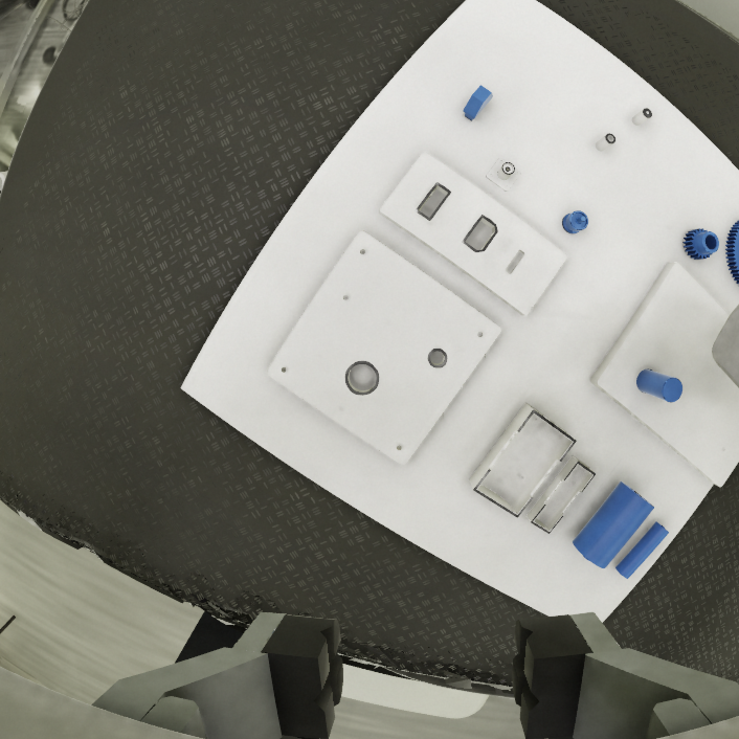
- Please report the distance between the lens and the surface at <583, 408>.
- Estimated at 0.303 m.
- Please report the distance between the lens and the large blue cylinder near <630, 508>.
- Estimated at 0.279 m.
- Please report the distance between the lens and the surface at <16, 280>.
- Estimated at 0.328 m.
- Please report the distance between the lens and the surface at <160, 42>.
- Estimated at 0.294 m.
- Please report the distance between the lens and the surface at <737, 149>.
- Estimated at 0.272 m.
